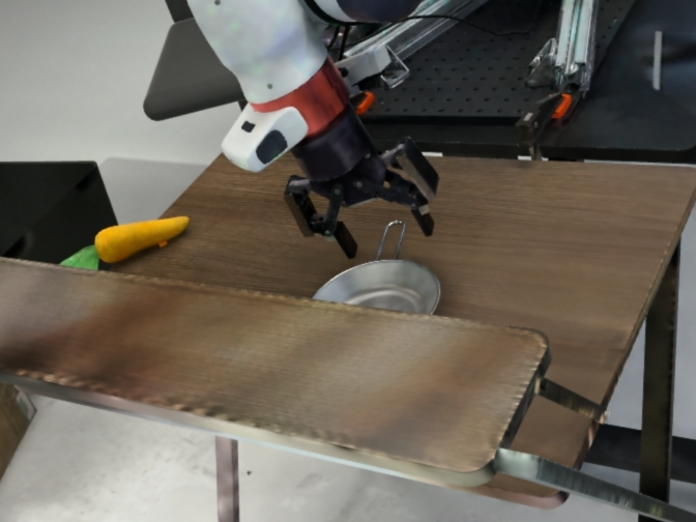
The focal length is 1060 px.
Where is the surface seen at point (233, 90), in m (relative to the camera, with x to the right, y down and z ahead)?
(-0.235, -0.350, 2.172)

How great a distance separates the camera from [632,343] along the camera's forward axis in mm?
931

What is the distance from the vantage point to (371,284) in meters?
1.07

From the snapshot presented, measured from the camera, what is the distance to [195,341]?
876 mm

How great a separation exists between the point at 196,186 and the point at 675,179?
59.7 cm

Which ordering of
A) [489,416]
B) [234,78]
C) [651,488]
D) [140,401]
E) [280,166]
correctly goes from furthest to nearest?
[234,78] → [280,166] → [651,488] → [140,401] → [489,416]

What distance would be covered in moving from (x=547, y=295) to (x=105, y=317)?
1.342 feet

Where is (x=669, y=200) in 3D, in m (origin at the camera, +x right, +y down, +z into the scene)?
(0.323, -0.061, 1.062)

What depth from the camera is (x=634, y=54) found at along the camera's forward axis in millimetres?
1306

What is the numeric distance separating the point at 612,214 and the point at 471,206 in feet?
0.51

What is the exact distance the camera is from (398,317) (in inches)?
32.59

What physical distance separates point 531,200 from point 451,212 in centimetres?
8.8

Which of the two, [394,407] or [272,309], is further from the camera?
[272,309]

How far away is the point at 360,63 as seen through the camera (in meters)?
1.03

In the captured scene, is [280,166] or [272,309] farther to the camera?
[280,166]

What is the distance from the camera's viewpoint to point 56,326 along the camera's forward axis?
37.41 inches

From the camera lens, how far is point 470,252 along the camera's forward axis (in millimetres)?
1086

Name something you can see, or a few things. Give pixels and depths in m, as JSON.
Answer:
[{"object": "plush toy", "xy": [116, 248], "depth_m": 1.240}]
